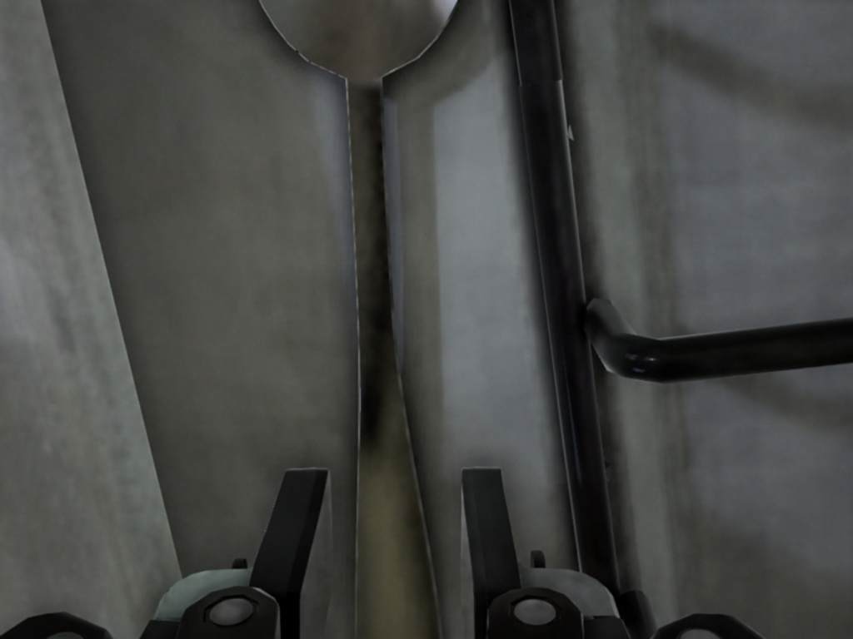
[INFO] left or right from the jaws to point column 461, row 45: right
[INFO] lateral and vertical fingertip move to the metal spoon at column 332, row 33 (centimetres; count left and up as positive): [+1.0, +7.7]
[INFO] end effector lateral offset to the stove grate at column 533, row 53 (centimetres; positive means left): -2.2
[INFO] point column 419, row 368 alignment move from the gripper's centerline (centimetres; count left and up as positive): [-0.4, +1.9]
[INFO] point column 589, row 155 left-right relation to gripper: right
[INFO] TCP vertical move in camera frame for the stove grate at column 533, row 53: up
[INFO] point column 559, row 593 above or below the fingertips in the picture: below
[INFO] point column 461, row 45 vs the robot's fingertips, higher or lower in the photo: higher
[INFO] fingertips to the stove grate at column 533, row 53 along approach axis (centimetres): 1.8
